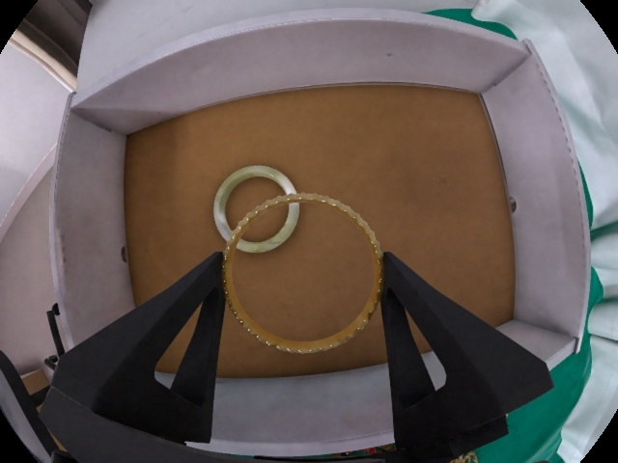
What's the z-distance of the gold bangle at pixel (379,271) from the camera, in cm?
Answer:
9.6 centimetres
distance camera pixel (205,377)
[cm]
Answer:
7.4 centimetres
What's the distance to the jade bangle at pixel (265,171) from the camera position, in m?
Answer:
0.212 metres
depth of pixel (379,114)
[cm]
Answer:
22.9 centimetres
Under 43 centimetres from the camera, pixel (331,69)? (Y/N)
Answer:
Y
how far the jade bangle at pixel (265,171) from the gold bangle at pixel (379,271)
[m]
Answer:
0.152 metres
